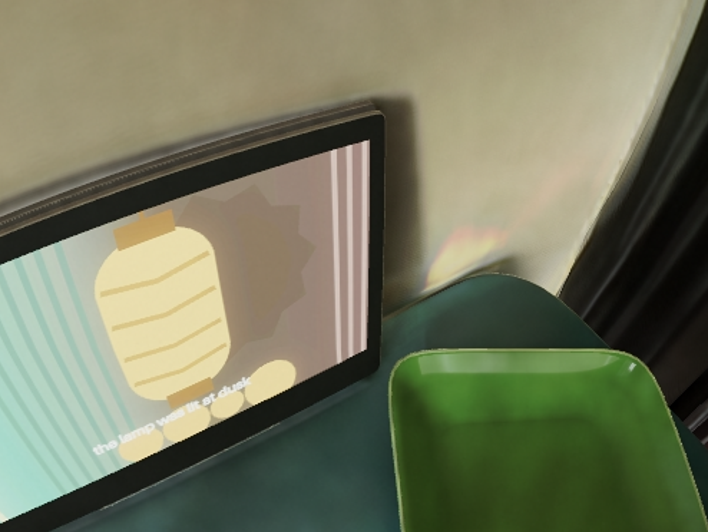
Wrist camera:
Point (125, 386) is at a depth of 241 mm.
Measured point to point, the black tablet at (118, 283) and the green square tray at (531, 488) are 285 mm apart.
The green square tray at (531, 488) is at a depth of 334 mm.
The photo places the black tablet at (118, 283) at a depth of 215 mm.
The distance between the lens and point (353, 334) is 324 mm.
Between point (314, 347) and point (641, 311), the lens is nearest to point (314, 347).
